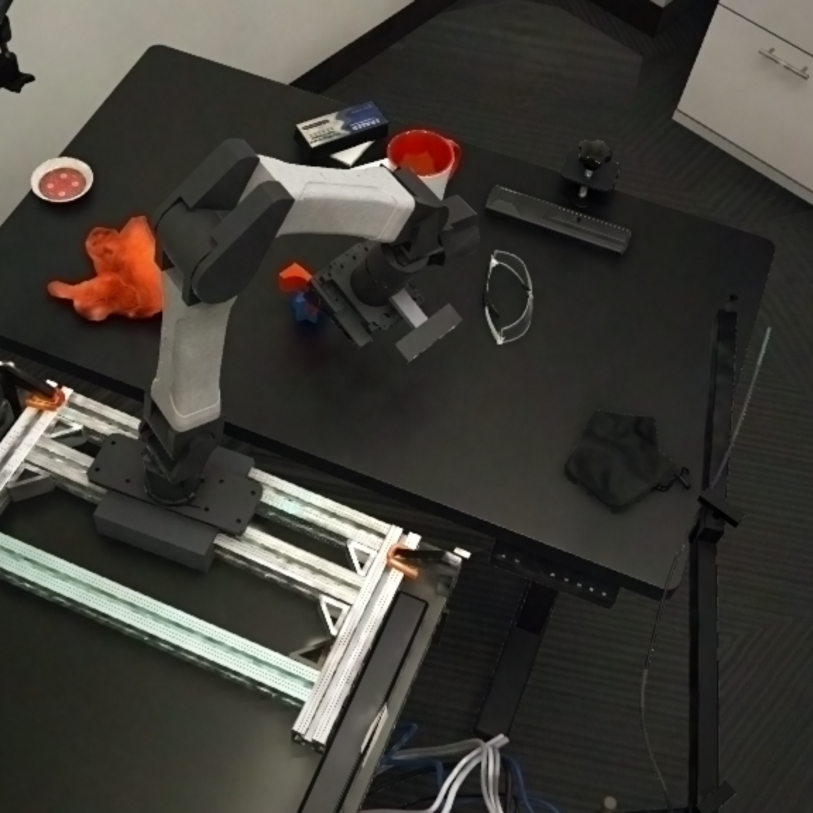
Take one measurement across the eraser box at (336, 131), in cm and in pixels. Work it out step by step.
True size ≈ 13.5 cm
Edge pixels: (298, 144), (385, 116)
Apparent size = √((385 - 298)² + (144 - 116)²) = 91 px
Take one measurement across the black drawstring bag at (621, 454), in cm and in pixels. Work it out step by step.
True size ≈ 11.8 cm
Edge pixels: (587, 420), (656, 489)
Apparent size = √((656 - 587)² + (489 - 420)²) = 98 px
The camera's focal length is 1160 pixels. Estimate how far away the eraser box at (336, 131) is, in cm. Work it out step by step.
Depth = focal length × true size / apparent size = 1160 × 13.5 / 91 = 172.1 cm
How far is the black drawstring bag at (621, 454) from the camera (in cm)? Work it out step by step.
Depth = focal length × true size / apparent size = 1160 × 11.8 / 98 = 139.7 cm
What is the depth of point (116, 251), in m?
1.540
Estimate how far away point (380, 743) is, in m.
1.252
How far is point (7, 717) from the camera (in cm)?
124.7
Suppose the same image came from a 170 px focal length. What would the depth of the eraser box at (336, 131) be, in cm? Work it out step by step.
Depth = focal length × true size / apparent size = 170 × 13.5 / 91 = 25.2 cm
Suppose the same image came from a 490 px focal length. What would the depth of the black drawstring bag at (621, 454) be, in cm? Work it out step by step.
Depth = focal length × true size / apparent size = 490 × 11.8 / 98 = 59.0 cm
